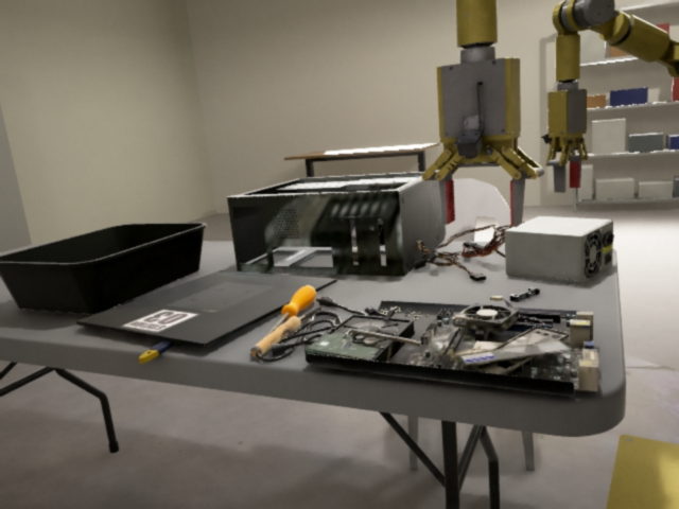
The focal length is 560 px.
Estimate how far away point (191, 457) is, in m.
1.87
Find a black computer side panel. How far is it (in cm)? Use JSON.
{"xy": [242, 296], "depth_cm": 105.5}
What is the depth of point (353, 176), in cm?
145.7
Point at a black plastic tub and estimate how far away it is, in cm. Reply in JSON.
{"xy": [42, 280], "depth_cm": 106.3}
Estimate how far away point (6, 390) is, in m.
1.59
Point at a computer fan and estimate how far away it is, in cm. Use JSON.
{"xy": [485, 320], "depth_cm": 74.8}
